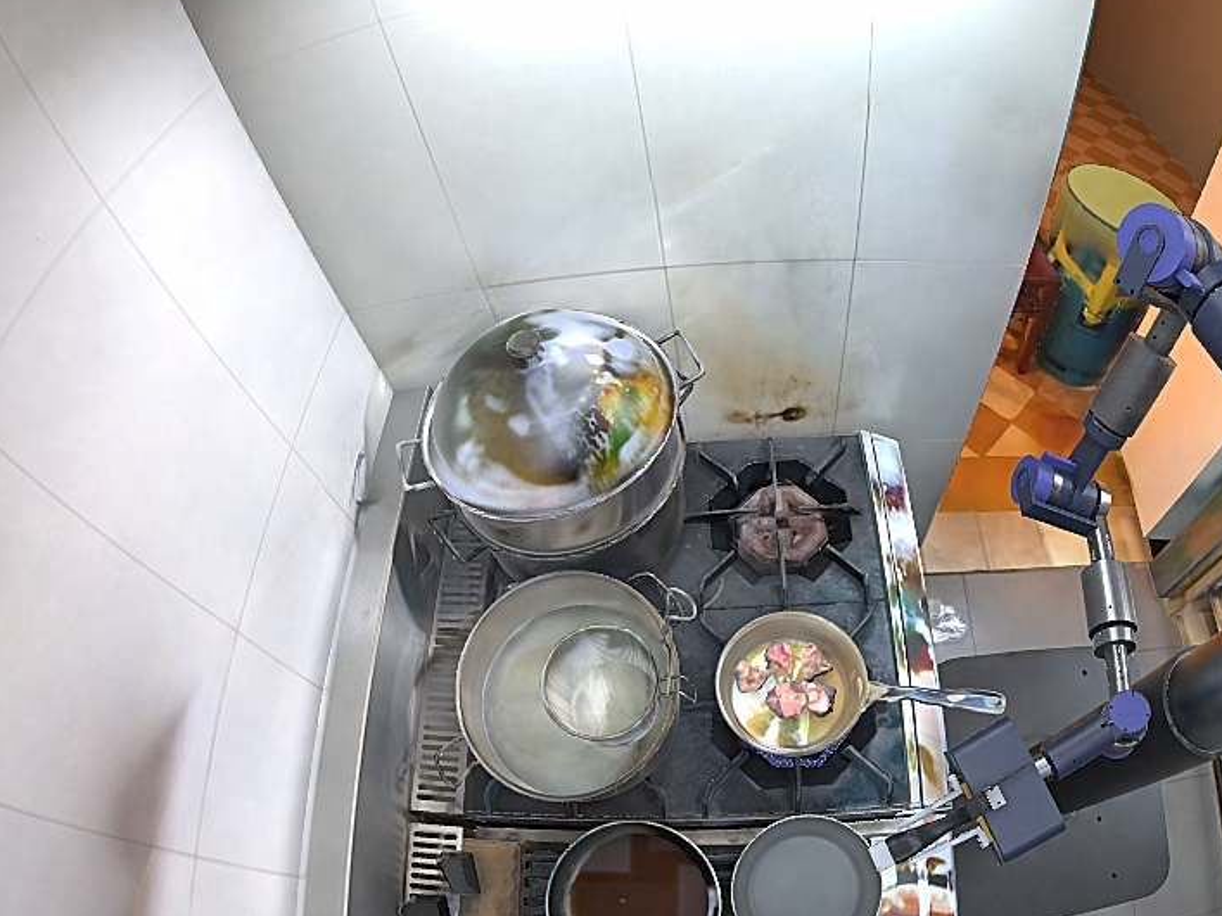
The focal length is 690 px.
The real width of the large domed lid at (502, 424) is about 29.1 cm.
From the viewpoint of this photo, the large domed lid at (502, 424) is 73.7 cm away.
